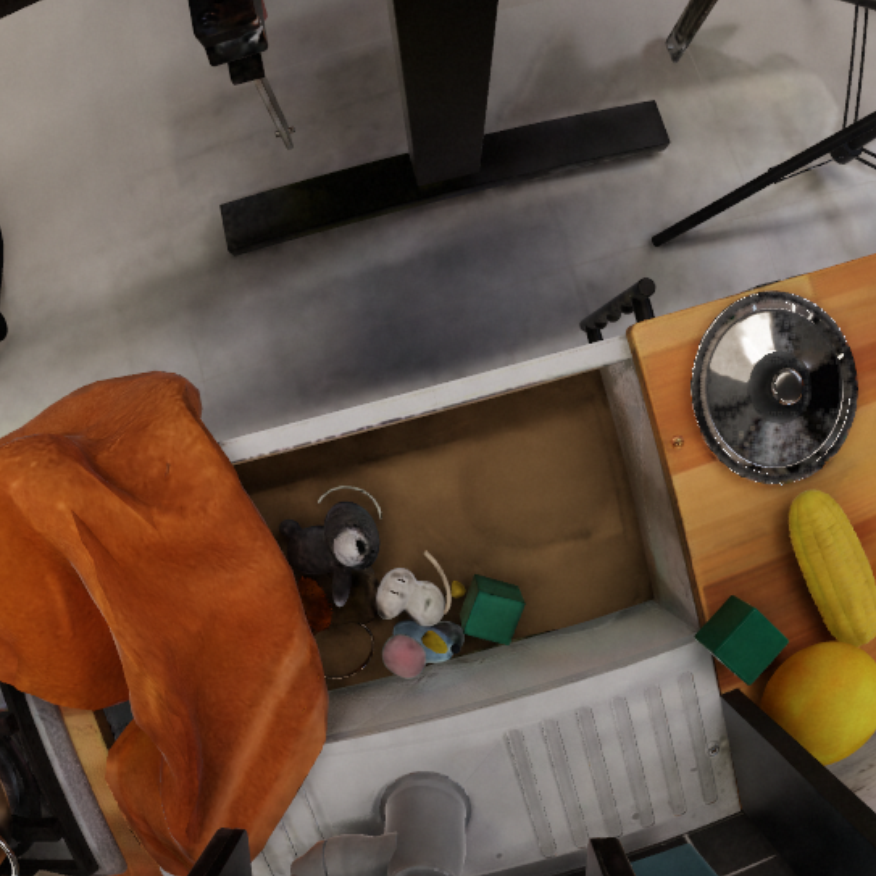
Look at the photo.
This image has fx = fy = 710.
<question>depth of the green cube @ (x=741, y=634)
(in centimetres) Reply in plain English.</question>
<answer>Around 29.6 cm.</answer>
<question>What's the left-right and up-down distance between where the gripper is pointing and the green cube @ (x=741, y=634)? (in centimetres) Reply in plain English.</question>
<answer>About 14.2 cm to the right and 1.4 cm up.</answer>
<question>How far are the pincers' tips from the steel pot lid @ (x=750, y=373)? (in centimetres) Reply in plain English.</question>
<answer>The gap is 26.6 cm.</answer>
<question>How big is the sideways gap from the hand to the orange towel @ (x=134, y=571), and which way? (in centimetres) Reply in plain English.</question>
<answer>Looks like 14.5 cm to the left.</answer>
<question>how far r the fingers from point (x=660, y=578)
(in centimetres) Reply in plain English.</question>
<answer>28.1 cm in a straight line.</answer>
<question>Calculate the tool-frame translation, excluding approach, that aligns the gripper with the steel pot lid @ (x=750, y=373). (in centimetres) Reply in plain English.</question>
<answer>The in-plane displacement from the gripper axis to the steel pot lid @ (x=750, y=373) amounts to 15.5 cm to the right and 13.9 cm up.</answer>
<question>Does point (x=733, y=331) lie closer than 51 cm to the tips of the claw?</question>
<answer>yep</answer>
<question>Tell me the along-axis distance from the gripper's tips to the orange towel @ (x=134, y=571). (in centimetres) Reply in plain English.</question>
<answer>Roughly 15.1 cm ahead of the tips.</answer>
